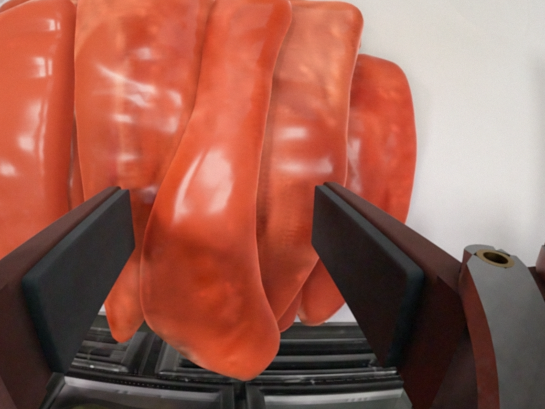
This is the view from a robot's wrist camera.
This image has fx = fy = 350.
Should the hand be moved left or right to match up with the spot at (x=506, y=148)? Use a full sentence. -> In this image, the spot at (x=506, y=148) sits on the gripper's right.
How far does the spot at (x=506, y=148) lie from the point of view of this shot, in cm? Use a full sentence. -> The distance from the camera to the spot at (x=506, y=148) is 15.1 centimetres.
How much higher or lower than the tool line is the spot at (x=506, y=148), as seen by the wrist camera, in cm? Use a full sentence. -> In the gripper's frame, the spot at (x=506, y=148) sits relative to its pointing line, up or down, at 2.6 centimetres up.
